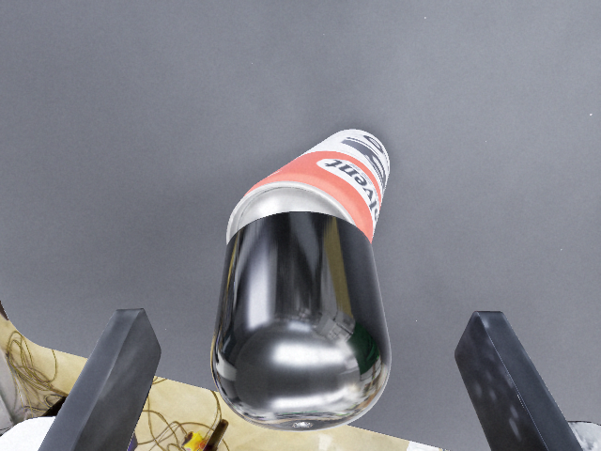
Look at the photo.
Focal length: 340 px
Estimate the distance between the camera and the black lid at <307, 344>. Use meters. 0.078 meters
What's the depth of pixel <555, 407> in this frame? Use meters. 0.068 meters
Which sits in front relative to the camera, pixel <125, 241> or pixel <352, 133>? pixel <352, 133>
